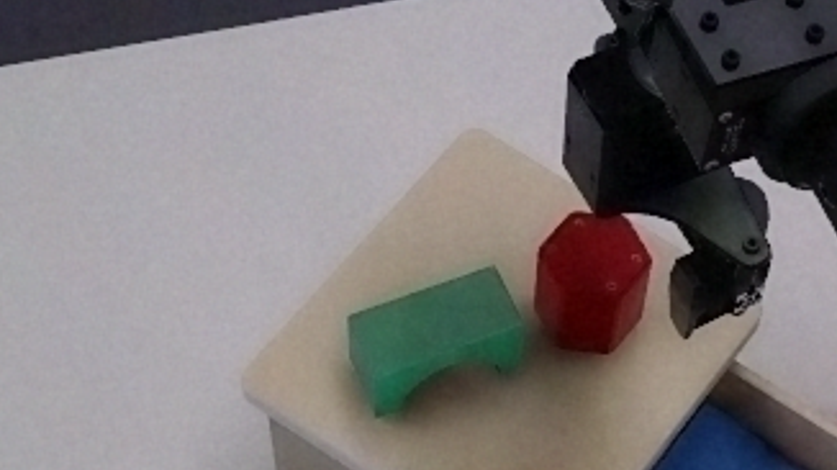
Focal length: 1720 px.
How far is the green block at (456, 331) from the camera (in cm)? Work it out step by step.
True size: about 6.5 cm
Endpoints: (354, 369), (515, 310)
Size in pixels = sqrt((515 - 354)^2 + (369 - 310)^2) = 171 px
Depth = focal length * true size / size in pixels = 1720 * 6.5 / 171 = 65.4 cm
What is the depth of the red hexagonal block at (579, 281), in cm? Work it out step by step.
True size: about 4.2 cm
Endpoints: (537, 276), (646, 289)
Size in pixels = sqrt((646 - 537)^2 + (289 - 276)^2) = 110 px
Depth = focal length * true size / size in pixels = 1720 * 4.2 / 110 = 65.7 cm
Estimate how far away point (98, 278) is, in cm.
78.4
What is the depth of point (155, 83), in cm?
84.7
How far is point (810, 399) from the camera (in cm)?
78.9
